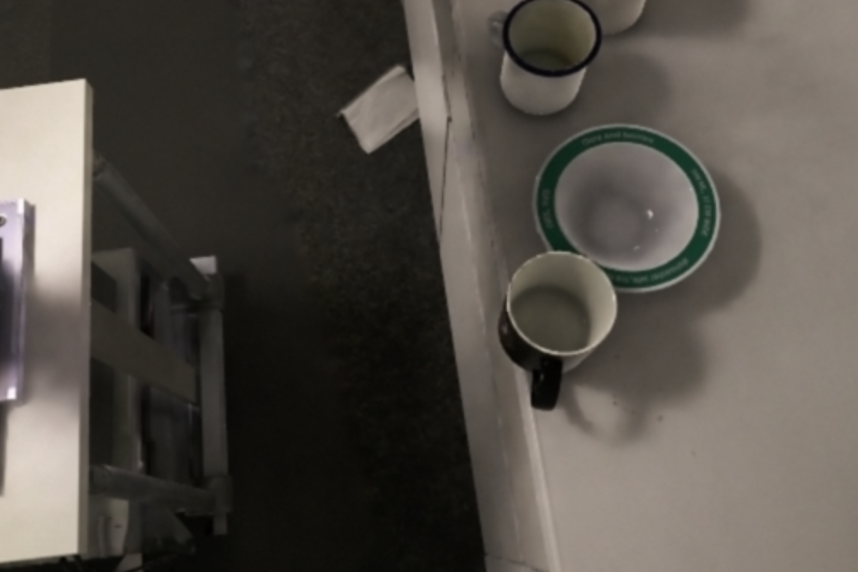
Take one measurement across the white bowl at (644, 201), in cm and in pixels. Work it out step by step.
Real size ~ 16.8 cm
Edges: (547, 157), (710, 253)
Size in pixels = sqrt((710 - 547)**2 + (253 - 157)**2) = 189 px
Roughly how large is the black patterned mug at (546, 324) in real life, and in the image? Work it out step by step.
Real size ~ 11.6 cm
Edges: (517, 364), (592, 262)
Size in pixels = sqrt((592 - 517)**2 + (364 - 262)**2) = 127 px
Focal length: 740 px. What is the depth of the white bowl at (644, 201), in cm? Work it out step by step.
Depth = focal length * real size / size in pixels = 740 * 16.8 / 189 = 65.8 cm
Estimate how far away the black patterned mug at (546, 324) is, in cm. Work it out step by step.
Depth = focal length * real size / size in pixels = 740 * 11.6 / 127 = 67.6 cm
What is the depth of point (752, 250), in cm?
70.5
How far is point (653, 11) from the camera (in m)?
0.792
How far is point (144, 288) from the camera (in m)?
1.425
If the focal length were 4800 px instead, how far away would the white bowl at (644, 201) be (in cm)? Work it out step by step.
Depth = focal length * real size / size in pixels = 4800 * 16.8 / 189 = 426.7 cm
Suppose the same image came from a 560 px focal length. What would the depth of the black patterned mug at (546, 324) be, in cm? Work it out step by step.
Depth = focal length * real size / size in pixels = 560 * 11.6 / 127 = 51.1 cm
